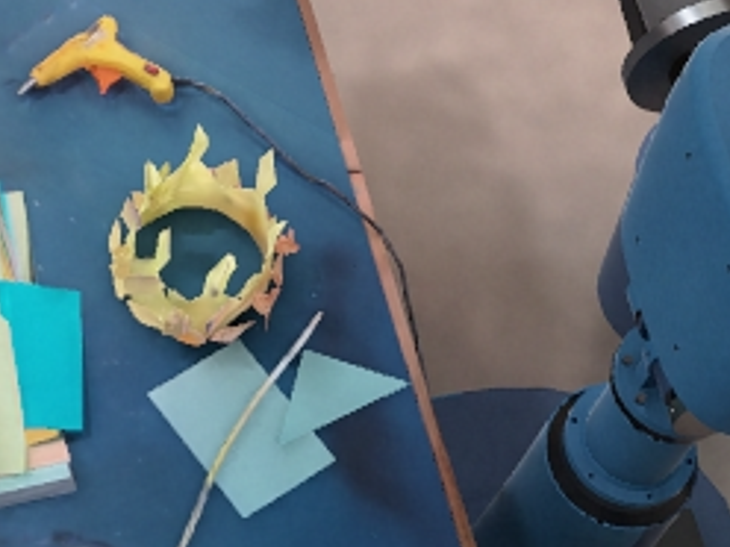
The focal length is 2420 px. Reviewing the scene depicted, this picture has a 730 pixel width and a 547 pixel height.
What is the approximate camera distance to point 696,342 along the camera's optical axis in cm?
201.2

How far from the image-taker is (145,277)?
2.211m

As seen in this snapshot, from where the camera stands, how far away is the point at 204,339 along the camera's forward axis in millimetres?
2238

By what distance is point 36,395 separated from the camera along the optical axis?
2.191 metres

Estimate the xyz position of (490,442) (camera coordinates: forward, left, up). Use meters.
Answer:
(2.812, -0.145, -0.197)

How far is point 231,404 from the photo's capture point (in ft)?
7.334

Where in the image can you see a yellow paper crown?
(189, 330)

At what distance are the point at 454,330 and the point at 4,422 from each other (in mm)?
1123

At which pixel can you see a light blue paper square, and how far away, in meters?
(213,398), 2.234 meters

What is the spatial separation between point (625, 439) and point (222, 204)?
445 mm

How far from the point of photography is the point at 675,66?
207.6 centimetres

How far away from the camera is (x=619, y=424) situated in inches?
89.90

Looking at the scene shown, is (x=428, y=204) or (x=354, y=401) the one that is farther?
(x=428, y=204)

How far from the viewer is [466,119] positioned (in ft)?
11.066

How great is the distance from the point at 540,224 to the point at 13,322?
123.1cm

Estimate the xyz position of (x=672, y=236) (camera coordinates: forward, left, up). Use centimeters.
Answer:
(202.2, -25.8, 3.1)

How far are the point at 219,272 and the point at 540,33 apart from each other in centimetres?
138.8
